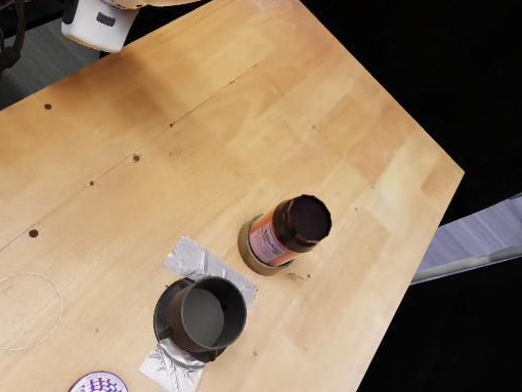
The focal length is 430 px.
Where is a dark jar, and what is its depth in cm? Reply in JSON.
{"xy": [270, 245], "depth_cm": 55.2}
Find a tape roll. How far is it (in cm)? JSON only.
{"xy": [243, 238], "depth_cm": 60.3}
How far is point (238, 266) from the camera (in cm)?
60.1
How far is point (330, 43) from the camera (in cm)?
89.9
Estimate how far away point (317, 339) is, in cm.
60.8
